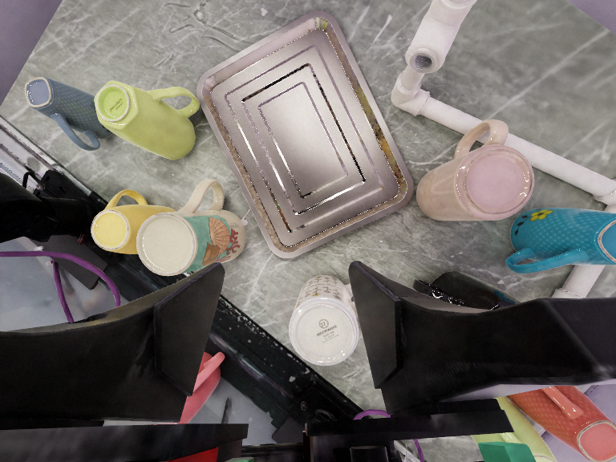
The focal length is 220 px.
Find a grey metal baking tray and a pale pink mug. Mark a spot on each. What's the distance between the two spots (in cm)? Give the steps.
Grey metal baking tray: at (349, 160), depth ≈ 37.3 cm
Pale pink mug: at (500, 192), depth ≈ 25.2 cm
Gap in the image plane ≈ 16.6 cm
Depth gap = 37.3 - 25.2 = 12.1 cm
Total distance = √(gap in the image plane² + depth gap²) = √(16.6² + 12.1²) = 20.5 cm
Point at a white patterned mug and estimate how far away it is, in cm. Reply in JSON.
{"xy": [328, 308], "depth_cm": 27.1}
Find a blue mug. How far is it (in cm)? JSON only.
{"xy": [572, 228], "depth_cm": 27.7}
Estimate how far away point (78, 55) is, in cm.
40.7
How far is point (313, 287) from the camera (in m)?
0.323
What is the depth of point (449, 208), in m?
0.286
